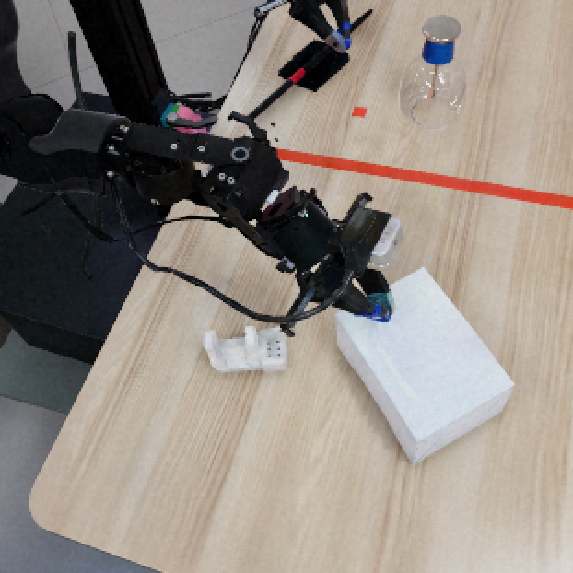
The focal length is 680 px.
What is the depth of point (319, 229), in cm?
61.0
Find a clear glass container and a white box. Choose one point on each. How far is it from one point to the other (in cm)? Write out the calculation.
Clear glass container: pixel (422, 93), depth ~ 89.6 cm
White box: pixel (430, 400), depth ~ 65.3 cm
Difference in the image plane ~ 34.0 cm
Depth difference = 89.6 - 65.3 = 24.3 cm
Distance = sqrt(difference in the image plane**2 + depth difference**2) = sqrt(34.0**2 + 24.3**2) = 41.8 cm
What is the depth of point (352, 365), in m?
0.757
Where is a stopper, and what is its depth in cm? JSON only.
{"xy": [444, 35], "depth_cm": 83.9}
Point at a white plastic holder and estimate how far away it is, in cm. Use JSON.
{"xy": [269, 354], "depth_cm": 78.1}
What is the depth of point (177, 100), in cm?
136.6
